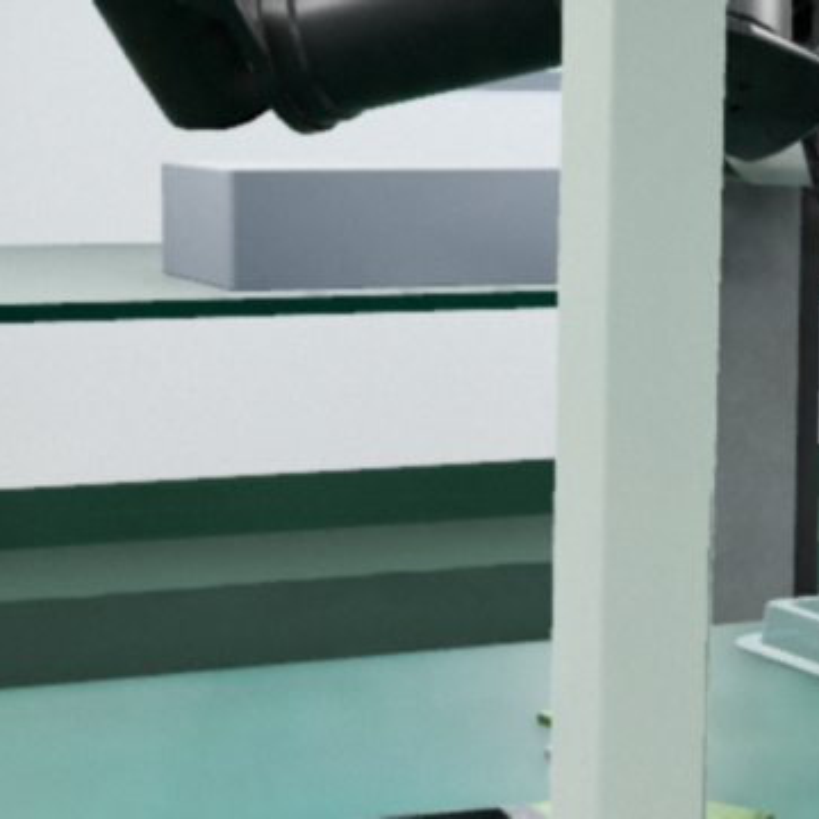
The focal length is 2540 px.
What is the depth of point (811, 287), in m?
1.645
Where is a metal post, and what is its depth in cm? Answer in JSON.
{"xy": [622, 642], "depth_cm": 85.6}
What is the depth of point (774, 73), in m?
1.016
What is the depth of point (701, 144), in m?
0.846
